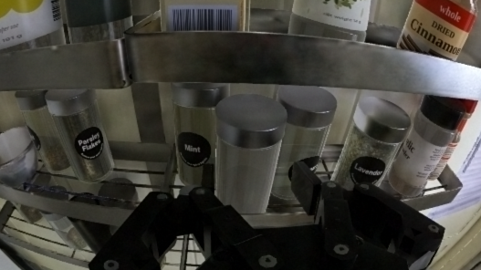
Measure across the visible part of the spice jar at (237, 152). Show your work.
True size ≈ 4.1 cm
Endpoints: (215, 151), (279, 155)
Size in the image = sqrt((279 - 215)^2 + (155 - 151)^2) = 64 px
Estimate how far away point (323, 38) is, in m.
0.101
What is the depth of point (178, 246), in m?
0.355
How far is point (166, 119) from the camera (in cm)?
22.8
